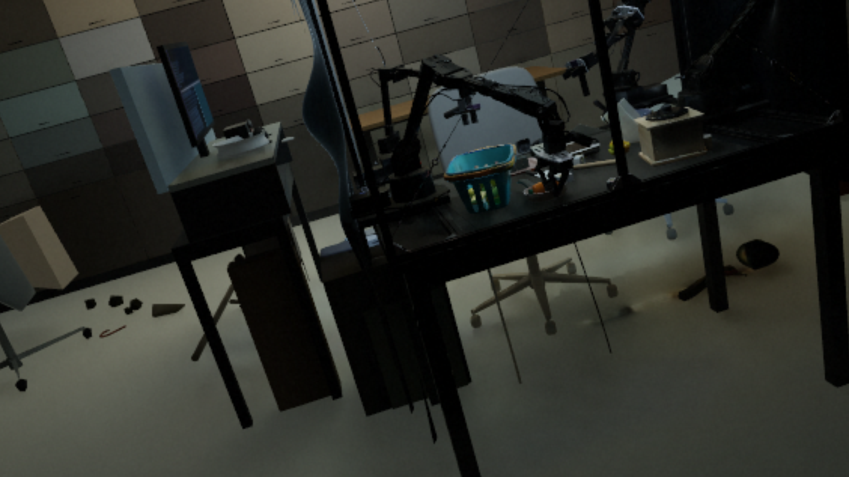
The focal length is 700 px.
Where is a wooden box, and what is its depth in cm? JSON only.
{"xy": [684, 128], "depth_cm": 184.8}
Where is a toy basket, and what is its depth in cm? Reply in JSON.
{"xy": [476, 176], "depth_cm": 178.9}
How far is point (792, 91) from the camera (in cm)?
194.0
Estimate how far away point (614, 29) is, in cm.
198.6
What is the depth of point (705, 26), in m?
2.266
